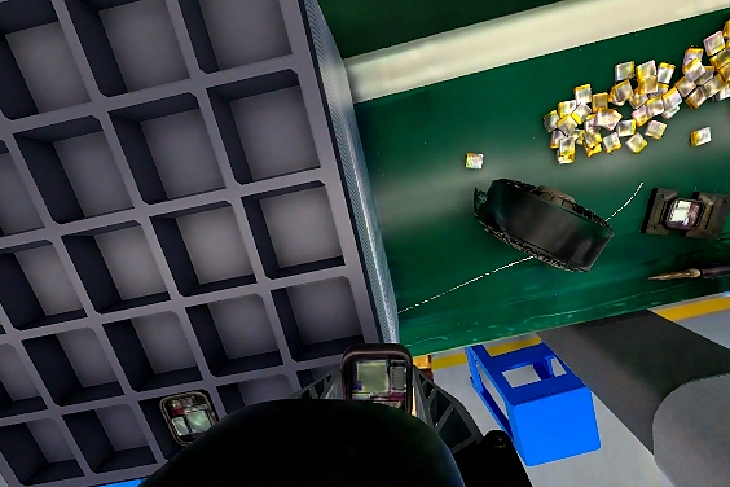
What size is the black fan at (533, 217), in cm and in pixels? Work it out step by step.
Physical size ≈ 13.6 cm
Opposite edges: (475, 188), (601, 251)
Size in pixels = √((601 - 475)² + (251 - 188)²) = 141 px
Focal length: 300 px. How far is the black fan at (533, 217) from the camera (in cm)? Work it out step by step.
Distance from the camera = focal length × physical size / size in pixels = 300 × 13.6 / 141 = 28.9 cm
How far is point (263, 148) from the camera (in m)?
0.18
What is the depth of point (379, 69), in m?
0.34
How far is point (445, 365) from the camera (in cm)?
128.2
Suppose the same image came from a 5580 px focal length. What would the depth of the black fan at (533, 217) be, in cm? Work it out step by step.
Distance from the camera = focal length × physical size / size in pixels = 5580 × 13.6 / 141 = 538.2 cm
